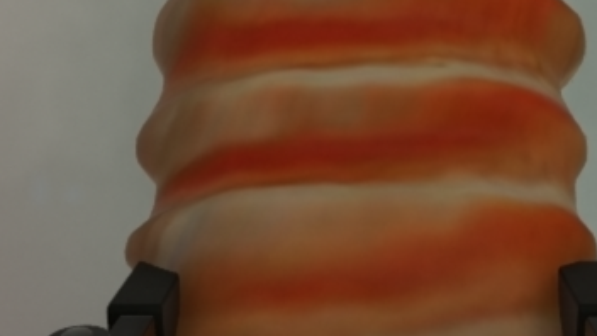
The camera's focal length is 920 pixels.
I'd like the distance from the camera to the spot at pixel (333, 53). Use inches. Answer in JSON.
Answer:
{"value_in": 5.1}
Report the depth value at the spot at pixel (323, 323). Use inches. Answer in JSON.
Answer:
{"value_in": 4.5}
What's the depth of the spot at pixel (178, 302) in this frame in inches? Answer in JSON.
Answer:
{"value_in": 4.9}
